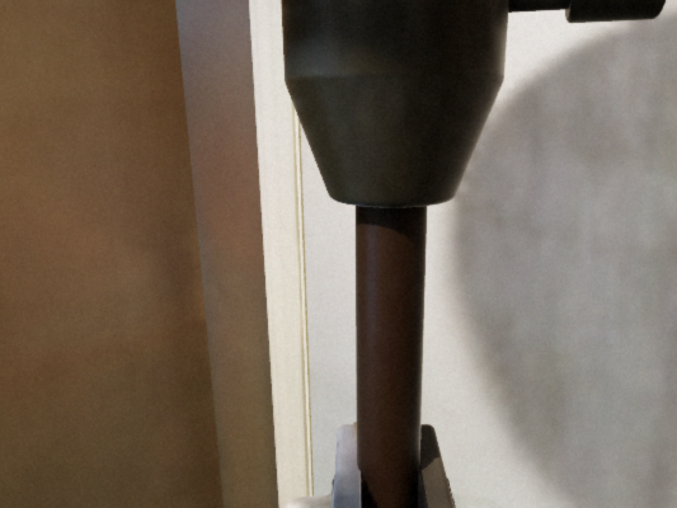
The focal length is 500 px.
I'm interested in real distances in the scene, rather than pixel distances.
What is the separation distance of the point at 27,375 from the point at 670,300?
661 millimetres

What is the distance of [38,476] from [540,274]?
0.648 m

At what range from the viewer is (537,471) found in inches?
15.59

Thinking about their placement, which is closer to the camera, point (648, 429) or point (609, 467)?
point (648, 429)

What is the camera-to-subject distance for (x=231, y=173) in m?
0.625

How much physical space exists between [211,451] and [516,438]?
0.561 m

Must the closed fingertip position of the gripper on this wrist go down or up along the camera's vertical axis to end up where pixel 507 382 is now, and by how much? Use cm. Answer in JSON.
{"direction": "down", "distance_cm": 4.5}

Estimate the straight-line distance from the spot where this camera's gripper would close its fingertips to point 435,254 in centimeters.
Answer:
29.5

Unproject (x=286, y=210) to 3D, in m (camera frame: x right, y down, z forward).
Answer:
(-0.056, -0.047, 0.545)

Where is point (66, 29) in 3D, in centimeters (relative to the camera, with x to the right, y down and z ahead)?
(-30.2, -24.9, 57.0)

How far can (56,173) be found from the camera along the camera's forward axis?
0.591 m

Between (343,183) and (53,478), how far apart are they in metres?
0.726

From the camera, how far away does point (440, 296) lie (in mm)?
435

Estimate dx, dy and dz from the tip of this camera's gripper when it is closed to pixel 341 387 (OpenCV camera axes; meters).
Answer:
(-0.011, 0.086, 0.396)

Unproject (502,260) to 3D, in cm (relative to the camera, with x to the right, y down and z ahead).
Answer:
(12.6, 0.5, 38.3)

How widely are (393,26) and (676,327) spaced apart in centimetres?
30.6

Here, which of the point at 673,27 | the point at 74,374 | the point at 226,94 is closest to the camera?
the point at 673,27

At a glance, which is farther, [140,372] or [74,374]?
[140,372]

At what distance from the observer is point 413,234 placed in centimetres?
10.8

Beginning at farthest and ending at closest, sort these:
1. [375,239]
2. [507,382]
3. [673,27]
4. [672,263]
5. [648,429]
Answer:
[507,382], [648,429], [672,263], [673,27], [375,239]

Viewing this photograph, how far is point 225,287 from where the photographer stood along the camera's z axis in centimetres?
69.5

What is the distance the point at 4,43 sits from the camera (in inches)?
21.09

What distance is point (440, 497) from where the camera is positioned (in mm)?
116

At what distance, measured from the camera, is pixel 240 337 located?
0.691 metres

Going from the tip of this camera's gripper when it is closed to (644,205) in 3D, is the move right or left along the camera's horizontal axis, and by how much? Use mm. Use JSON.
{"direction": "right", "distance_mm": 174}

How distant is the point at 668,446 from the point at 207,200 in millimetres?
569

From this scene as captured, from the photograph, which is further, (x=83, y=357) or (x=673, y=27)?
(x=83, y=357)
